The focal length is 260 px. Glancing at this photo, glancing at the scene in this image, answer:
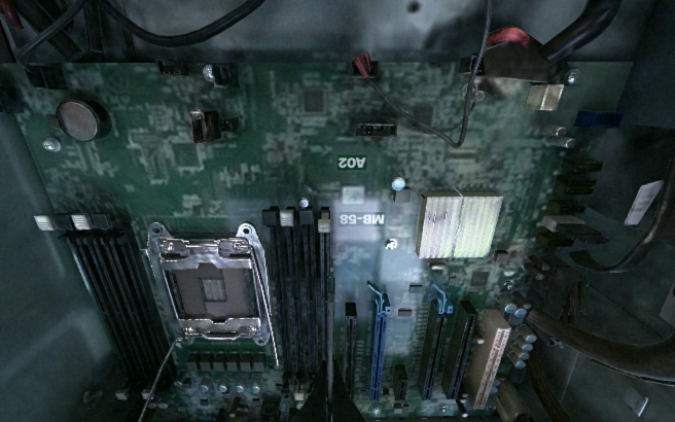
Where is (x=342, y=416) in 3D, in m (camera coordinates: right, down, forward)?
(0.002, 0.089, 0.119)

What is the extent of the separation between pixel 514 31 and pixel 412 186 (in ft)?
0.274

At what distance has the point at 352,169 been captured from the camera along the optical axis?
15.1 centimetres

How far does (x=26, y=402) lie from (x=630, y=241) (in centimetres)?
35.2

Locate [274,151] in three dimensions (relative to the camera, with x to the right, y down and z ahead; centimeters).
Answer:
(-3.7, -3.4, 14.6)

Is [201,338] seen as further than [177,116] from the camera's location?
Yes

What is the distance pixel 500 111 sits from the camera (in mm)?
139

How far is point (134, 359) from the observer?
20.3 cm

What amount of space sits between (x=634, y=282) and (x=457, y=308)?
93mm

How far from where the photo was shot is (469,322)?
0.187m

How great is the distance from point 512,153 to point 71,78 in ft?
0.793

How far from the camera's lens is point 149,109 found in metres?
0.135

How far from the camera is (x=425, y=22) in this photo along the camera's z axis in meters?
0.128

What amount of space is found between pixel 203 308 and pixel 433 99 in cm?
20.2

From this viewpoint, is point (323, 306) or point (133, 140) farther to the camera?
point (323, 306)

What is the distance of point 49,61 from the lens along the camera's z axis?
0.134 metres

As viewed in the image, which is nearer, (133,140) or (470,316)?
(133,140)

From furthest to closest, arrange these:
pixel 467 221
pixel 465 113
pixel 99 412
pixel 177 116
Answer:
pixel 99 412 > pixel 467 221 > pixel 177 116 > pixel 465 113

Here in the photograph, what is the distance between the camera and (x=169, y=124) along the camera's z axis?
138 millimetres

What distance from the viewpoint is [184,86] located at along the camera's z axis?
131mm

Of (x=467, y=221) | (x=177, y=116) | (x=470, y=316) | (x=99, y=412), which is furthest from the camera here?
(x=99, y=412)

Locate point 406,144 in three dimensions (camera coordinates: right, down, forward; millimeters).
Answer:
(39, -38, 146)

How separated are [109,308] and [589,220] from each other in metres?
0.325
